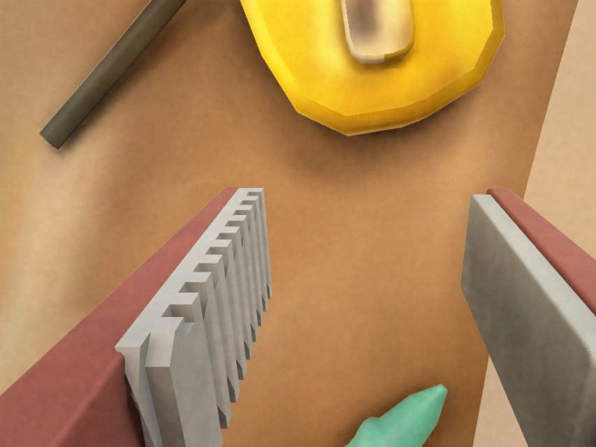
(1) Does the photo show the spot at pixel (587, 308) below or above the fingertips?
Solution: The spot at pixel (587, 308) appears below the fingertips in the photo.
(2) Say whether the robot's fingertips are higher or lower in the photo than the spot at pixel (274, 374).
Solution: The robot's fingertips are higher in the photo.
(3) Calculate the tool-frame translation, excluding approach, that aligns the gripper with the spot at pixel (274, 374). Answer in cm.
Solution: You'd move 2.9 cm left and 6.9 cm down.
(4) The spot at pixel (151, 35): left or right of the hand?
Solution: Hmm, left.
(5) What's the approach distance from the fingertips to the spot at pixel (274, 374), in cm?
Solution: Roughly 4.4 cm.
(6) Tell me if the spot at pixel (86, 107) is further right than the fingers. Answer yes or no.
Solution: no
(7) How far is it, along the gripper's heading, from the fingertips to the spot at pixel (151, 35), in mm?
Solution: 61 mm or so.
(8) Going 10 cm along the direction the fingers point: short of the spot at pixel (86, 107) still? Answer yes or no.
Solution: no
